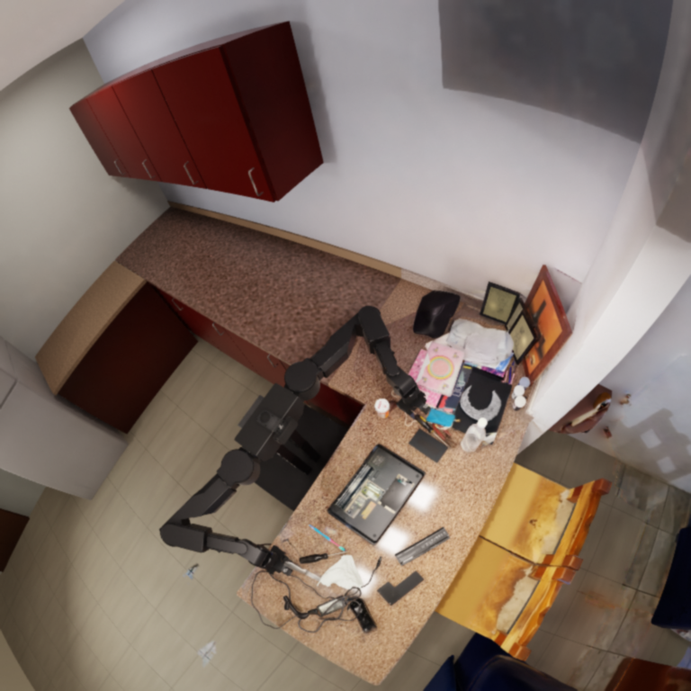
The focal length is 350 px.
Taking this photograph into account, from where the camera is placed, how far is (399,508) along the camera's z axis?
1204 millimetres

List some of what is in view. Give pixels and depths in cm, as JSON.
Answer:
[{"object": "white plastic bag", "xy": [479, 349], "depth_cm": 148.9}, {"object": "black board", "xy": [481, 396], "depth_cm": 139.7}, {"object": "wooden framed orange painting", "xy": [542, 308], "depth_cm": 123.3}, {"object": "wooden chair", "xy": [498, 570], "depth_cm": 118.5}, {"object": "black laptop", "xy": [398, 474], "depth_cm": 127.4}]

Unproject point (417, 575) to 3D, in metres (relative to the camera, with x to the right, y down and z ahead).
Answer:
(0.266, 0.844, 1.077)

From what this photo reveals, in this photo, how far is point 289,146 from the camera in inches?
48.41

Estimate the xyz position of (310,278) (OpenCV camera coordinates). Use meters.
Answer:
(-0.193, -0.373, 1.920)

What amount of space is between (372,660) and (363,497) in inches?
26.45

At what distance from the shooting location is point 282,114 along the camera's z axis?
111.8 centimetres

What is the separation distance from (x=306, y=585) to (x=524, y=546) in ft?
3.066

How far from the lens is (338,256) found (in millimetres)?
1977

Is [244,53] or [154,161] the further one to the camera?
[154,161]

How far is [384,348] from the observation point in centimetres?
130.3

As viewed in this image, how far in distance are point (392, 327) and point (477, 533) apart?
99.9 cm

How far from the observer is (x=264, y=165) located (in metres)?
1.185

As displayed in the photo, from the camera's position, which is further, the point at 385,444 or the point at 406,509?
the point at 385,444

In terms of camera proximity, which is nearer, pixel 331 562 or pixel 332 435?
pixel 331 562

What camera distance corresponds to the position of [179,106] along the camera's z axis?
42.57 inches

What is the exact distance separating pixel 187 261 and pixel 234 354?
776 mm

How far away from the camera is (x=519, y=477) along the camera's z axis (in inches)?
54.53
